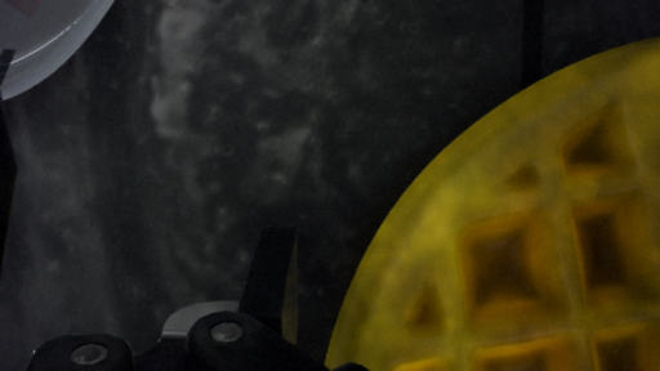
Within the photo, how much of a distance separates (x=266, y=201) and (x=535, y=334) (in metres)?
0.070

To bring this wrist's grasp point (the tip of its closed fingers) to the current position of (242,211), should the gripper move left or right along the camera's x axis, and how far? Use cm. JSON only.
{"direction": "left", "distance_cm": 5.7}

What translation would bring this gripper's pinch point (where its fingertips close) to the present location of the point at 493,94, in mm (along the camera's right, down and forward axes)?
(1, -34, 13)

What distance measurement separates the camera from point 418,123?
0.610ft

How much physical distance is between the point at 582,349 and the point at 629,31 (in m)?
0.082

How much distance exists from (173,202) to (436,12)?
0.076 meters

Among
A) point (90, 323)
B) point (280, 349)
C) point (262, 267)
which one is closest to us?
point (280, 349)

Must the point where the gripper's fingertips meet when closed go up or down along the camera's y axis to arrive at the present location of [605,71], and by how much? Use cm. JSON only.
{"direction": "up", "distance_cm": 3.4}

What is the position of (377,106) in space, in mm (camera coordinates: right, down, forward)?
(11, -19, 186)

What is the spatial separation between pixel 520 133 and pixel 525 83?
3.8 centimetres

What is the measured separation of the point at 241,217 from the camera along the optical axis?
0.185m

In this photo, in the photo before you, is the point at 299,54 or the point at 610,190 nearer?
the point at 610,190

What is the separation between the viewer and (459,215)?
0.150 m

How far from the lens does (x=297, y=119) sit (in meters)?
0.186

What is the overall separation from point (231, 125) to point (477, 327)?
0.076 m

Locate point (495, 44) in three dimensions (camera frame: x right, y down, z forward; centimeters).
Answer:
(3.9, -3.3, 18.7)

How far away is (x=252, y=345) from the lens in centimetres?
11.2

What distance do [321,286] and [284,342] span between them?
7.2cm

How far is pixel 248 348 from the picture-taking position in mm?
111

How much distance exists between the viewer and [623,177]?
14.8 centimetres

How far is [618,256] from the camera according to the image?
15.5 centimetres

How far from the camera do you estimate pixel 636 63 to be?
0.151 m

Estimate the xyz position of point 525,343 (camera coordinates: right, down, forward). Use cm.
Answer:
(3.6, 2.9, 14.8)

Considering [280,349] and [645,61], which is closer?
[280,349]

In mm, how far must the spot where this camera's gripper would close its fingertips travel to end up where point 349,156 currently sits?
40

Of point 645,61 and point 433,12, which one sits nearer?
point 645,61

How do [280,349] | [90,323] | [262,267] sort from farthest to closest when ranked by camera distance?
[90,323], [262,267], [280,349]
